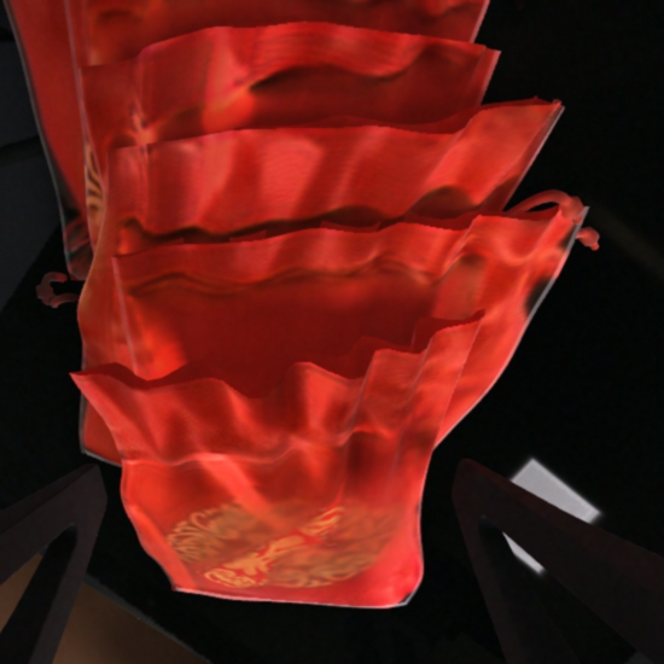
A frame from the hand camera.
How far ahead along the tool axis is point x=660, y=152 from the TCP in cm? 6.3
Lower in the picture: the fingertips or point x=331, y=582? Point x=331, y=582
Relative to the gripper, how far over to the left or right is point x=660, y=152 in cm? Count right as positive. +13.3
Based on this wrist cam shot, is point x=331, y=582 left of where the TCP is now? No
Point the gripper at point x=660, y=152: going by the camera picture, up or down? up
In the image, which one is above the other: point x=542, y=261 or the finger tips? Point x=542, y=261
